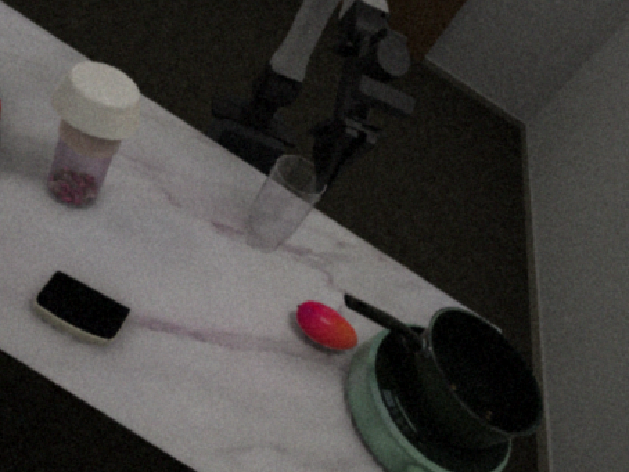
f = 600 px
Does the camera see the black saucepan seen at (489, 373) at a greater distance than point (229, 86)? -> Nope
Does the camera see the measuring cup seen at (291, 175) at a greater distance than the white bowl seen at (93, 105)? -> Yep
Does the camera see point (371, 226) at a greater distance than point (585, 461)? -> Yep
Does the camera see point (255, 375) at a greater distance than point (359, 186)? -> Nope
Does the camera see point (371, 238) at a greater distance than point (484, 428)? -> Yep
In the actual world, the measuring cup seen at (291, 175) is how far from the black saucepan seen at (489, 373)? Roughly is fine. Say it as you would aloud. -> Forty-six centimetres
